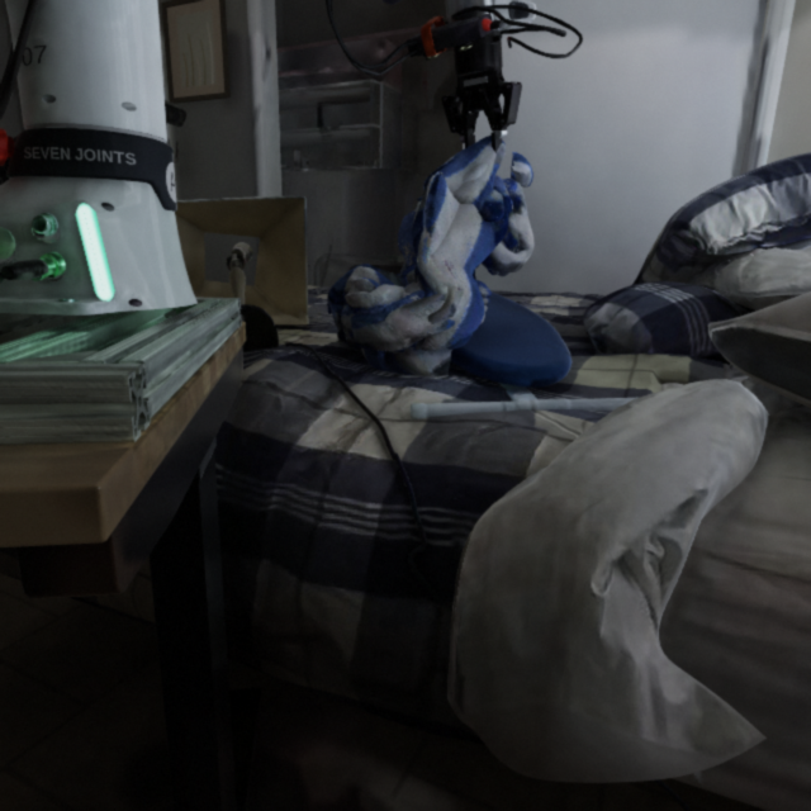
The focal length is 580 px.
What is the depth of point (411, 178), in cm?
274.1
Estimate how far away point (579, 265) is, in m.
2.04
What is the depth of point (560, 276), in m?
2.08
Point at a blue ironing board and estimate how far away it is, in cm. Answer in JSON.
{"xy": [540, 355], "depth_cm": 87.0}
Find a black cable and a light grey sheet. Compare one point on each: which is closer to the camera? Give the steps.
Black cable: pixel (402, 469), depth ≈ 66.5 cm
Light grey sheet: pixel (578, 581), depth ≈ 42.0 cm
Comparison: 42.0 < 66.5
Closer: light grey sheet
